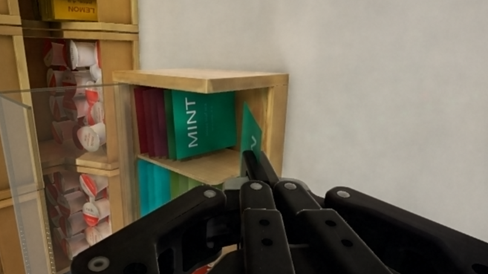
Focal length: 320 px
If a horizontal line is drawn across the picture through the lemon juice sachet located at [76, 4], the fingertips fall below it.
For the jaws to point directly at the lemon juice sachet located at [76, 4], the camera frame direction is up.
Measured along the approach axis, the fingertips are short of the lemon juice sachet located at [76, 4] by 23.9 cm.
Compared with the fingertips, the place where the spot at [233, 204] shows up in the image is lower.
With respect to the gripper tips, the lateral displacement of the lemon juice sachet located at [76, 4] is 15.7 cm to the left.
